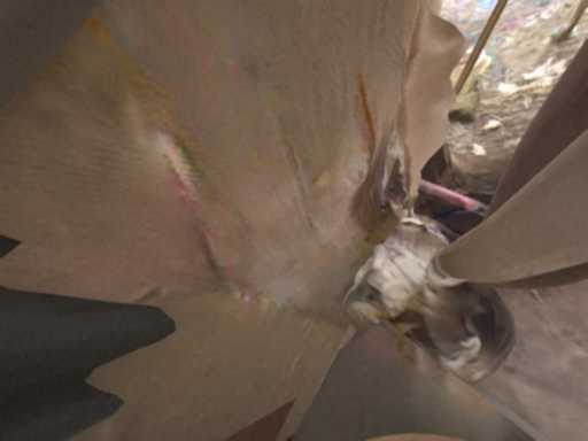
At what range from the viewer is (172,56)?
0.07 meters

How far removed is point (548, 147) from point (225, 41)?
208 mm

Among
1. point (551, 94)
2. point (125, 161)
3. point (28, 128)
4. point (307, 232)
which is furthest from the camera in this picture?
point (307, 232)

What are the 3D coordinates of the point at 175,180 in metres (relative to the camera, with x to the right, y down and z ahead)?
(-0.063, -0.021, 0.103)

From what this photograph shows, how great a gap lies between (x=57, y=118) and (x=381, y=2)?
15.3 cm

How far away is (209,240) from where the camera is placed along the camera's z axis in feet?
0.50

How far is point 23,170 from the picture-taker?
0.225 feet

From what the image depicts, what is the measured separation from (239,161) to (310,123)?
51mm

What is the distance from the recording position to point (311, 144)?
13.6 cm

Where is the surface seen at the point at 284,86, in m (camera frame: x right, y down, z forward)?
(-0.005, -0.069, 0.102)

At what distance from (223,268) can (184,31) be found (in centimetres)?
16.6

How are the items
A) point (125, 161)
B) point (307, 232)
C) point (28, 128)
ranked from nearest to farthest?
point (28, 128) < point (125, 161) < point (307, 232)

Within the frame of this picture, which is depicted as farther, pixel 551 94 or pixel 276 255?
pixel 276 255

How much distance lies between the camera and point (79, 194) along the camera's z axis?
83mm

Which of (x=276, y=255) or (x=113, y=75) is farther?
(x=276, y=255)

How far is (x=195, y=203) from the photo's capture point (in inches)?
4.80

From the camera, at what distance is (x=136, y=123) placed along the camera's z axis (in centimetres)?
7.7

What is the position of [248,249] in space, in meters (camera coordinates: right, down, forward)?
(-0.045, 0.029, 0.194)

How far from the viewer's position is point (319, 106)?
4.74 inches

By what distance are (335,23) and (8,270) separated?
19.3 centimetres

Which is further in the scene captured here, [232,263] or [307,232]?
[307,232]

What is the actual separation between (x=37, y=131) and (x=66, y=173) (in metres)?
0.02

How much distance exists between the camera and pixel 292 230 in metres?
0.21
